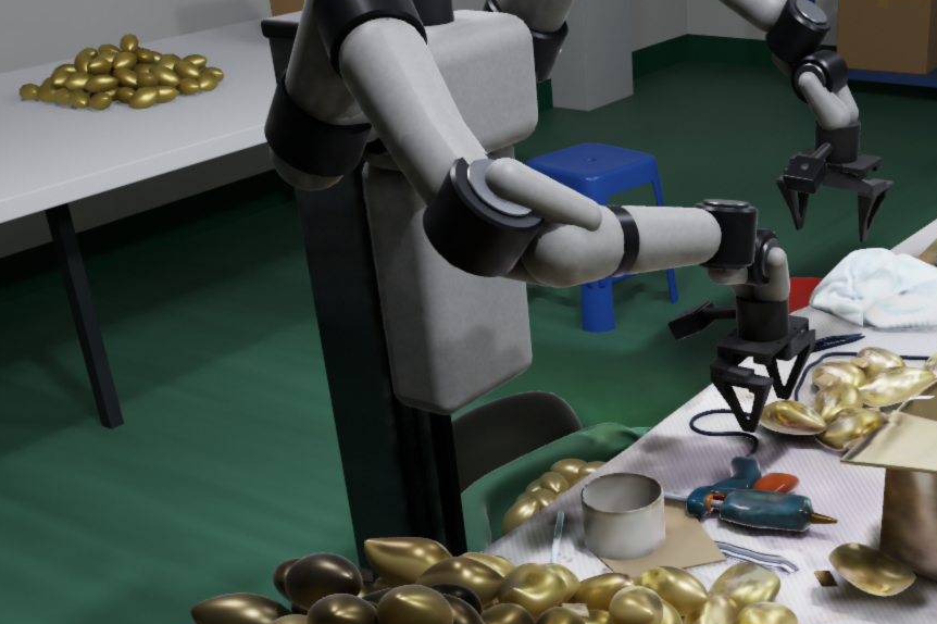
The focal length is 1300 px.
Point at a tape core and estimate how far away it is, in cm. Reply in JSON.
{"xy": [632, 504], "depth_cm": 143.3}
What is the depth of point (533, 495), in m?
2.297
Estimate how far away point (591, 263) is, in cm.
112.2
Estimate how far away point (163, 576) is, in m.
2.739
